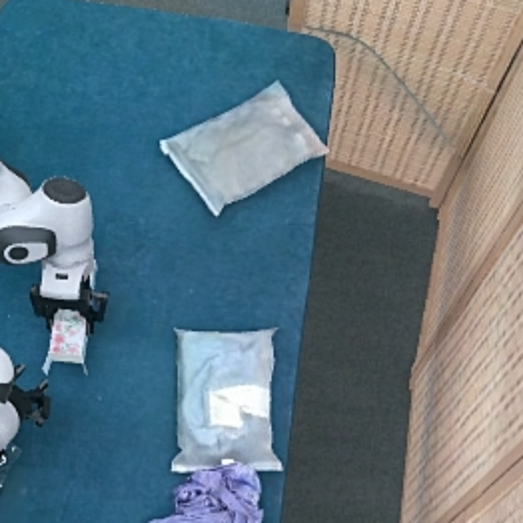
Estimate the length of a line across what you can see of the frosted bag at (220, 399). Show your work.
True span ~ 16.7 cm
Opposite edges: (178, 399), (269, 399)
Apparent span = 269 - 178 = 91 px
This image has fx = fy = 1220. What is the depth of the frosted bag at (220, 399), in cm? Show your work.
Distance = focal length * true span / apparent span = 1220 * 16.7 / 91 = 223.9 cm
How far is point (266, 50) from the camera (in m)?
2.517
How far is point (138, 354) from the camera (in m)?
2.266
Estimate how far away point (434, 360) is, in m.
2.782
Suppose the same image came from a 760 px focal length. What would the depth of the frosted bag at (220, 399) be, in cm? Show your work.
Distance = focal length * true span / apparent span = 760 * 16.7 / 91 = 139.5 cm
